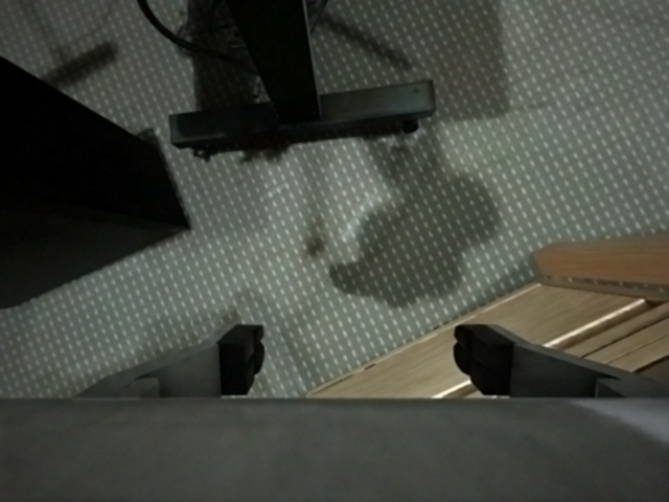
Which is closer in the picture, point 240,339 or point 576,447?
point 576,447

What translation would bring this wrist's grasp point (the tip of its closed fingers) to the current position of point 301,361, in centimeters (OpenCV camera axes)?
(-9.4, 24.4, 43.5)

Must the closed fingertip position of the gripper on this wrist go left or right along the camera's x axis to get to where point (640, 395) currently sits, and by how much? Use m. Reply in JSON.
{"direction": "right", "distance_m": 0.054}

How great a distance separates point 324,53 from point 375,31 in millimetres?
146

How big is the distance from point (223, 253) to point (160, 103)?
44.9cm

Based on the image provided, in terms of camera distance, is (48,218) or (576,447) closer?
(576,447)

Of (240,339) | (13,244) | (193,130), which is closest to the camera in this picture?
(240,339)

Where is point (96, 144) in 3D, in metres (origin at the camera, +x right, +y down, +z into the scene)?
(-0.442, -0.197, 0.379)

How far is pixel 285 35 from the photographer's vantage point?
11.12 inches

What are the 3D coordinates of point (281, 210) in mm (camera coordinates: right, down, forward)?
(-138, -105, 534)

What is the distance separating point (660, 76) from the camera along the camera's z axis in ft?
1.664

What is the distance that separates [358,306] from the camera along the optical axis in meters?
0.519

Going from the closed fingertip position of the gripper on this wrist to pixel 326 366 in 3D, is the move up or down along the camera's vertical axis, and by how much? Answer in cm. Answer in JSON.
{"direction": "down", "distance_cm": 25.6}

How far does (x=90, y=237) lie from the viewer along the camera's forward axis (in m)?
0.397

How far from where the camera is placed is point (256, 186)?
0.539 meters

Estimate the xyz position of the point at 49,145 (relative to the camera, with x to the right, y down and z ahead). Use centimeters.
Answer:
(-42.5, -15.7, 30.5)

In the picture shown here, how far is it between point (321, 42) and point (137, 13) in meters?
0.524

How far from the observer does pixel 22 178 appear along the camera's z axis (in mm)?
260

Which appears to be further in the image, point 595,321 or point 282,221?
point 282,221

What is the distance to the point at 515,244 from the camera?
1.667 feet

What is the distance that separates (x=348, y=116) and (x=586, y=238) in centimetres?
65.1

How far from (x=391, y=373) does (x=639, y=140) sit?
829 mm

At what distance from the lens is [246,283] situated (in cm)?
53.2

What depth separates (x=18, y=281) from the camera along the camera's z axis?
1.439 ft

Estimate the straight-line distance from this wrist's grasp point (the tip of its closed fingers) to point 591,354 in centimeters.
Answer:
38.6

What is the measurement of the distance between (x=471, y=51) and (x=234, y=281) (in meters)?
0.857

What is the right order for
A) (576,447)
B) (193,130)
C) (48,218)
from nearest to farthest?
1. (576,447)
2. (48,218)
3. (193,130)
